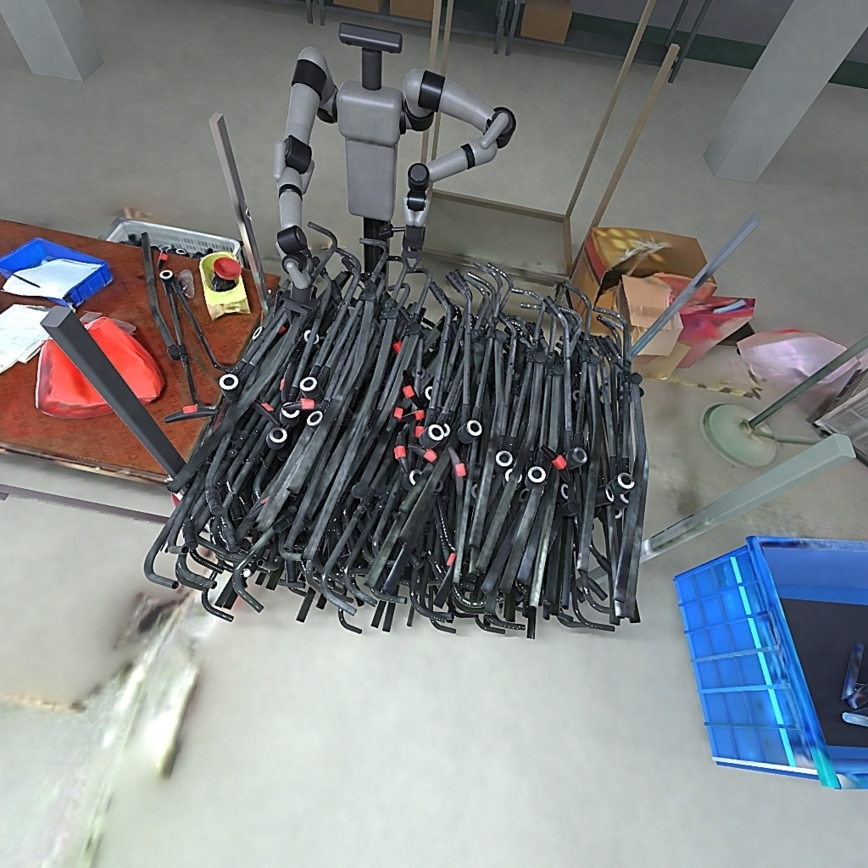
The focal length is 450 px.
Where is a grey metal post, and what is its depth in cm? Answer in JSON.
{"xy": [219, 130], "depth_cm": 105.4}
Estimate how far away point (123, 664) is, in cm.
164.4
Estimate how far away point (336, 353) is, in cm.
133.2
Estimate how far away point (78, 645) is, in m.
1.658
